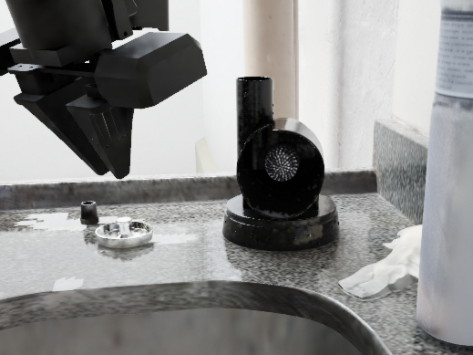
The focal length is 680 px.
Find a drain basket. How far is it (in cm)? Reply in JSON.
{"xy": [110, 235], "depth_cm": 53.3}
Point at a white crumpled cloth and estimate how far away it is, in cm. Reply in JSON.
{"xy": [391, 275], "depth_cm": 45.1}
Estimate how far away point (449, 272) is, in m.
0.360
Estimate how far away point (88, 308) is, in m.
0.447
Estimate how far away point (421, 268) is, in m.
0.380
